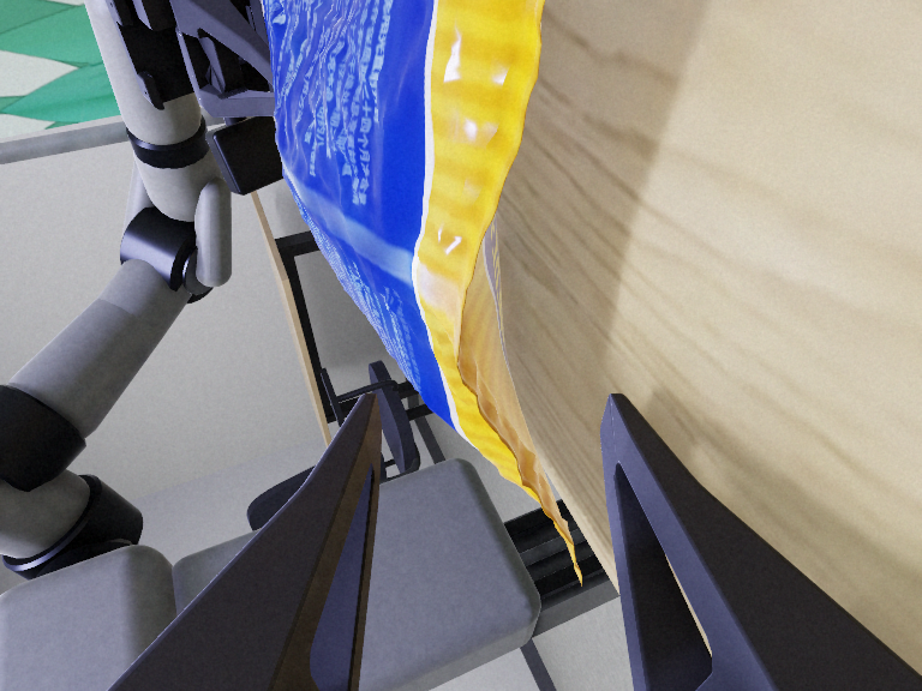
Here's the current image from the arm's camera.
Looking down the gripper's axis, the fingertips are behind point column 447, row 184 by 2.7 cm.
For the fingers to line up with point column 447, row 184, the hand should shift 1.0 cm left.
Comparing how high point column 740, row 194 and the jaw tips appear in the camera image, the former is higher.
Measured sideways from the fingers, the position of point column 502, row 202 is 0.6 cm right.
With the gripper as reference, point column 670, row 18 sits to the right.
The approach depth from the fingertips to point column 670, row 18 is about 2.5 cm.
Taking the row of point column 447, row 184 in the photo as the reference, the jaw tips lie below it.
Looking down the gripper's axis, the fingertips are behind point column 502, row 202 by 7.8 cm.
